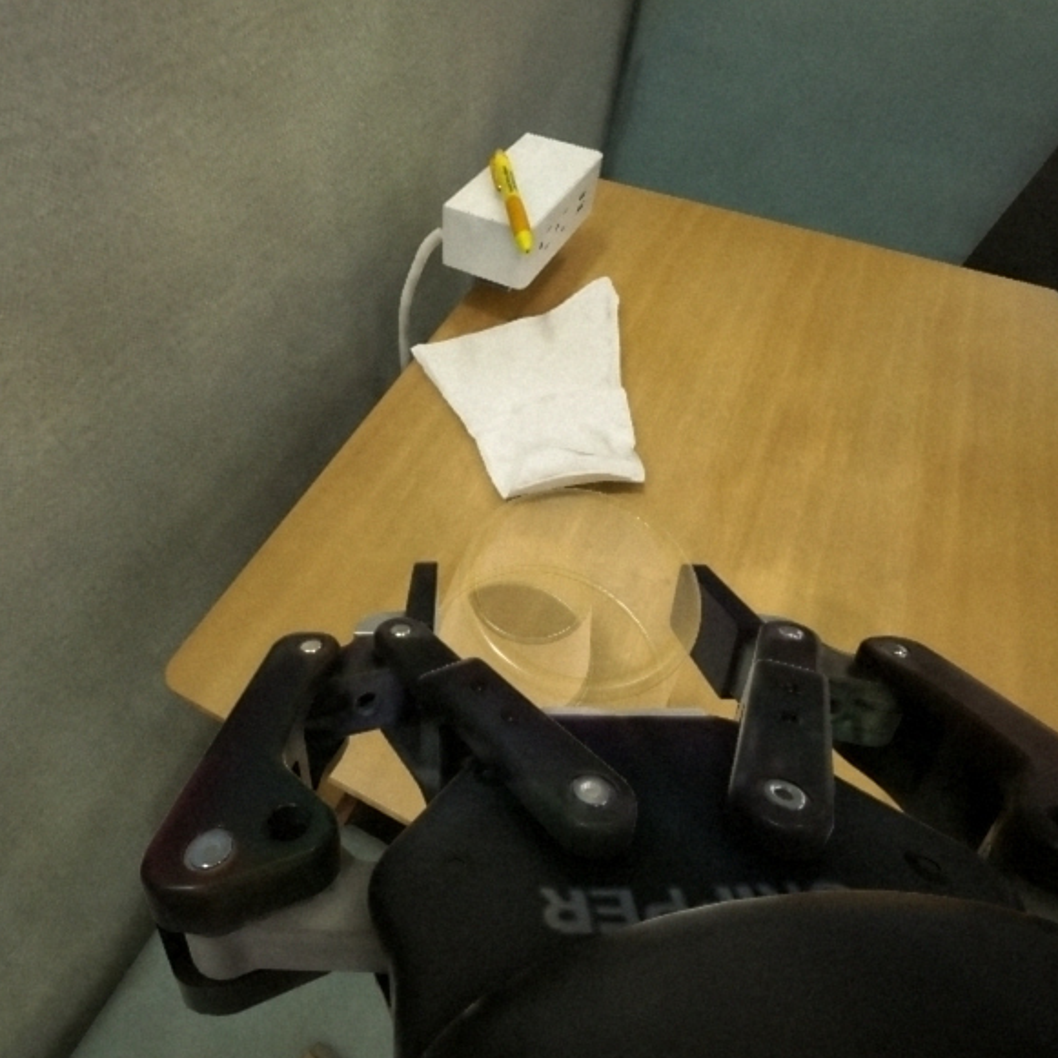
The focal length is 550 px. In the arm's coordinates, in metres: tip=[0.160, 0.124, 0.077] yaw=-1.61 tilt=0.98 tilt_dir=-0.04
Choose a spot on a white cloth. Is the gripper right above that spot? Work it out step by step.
White cloth: pixel (503, 394)
Where the gripper would land: (520, 674)
Offset right in the picture ~ 0.007 m, after correcting for the viewing angle (in raw pixels, the point is left of the landing spot)
Offset up in the picture ~ 0.227 m
Picture right, in the arm's axes = (cos(yaw), sin(yaw)) = (cos(-1.61), sin(-1.61)) = (-0.039, -0.999)
Picture up, in the arm's axes = (-sin(yaw), cos(yaw)) = (0.999, -0.039)
Move = offset right * picture right + offset up * picture up = 0.007 * (-0.039, -0.999) + 0.227 * (0.999, -0.039) = (0.227, -0.016) m
New position = tip + move = (0.160, 0.124) + (0.227, -0.016) = (0.387, 0.108) m
Distance to move = sqrt(0.227**2 + (-0.016)**2) = 0.228 m
Lined up (within 0.02 m)? 0.228 >= 0.02, so no
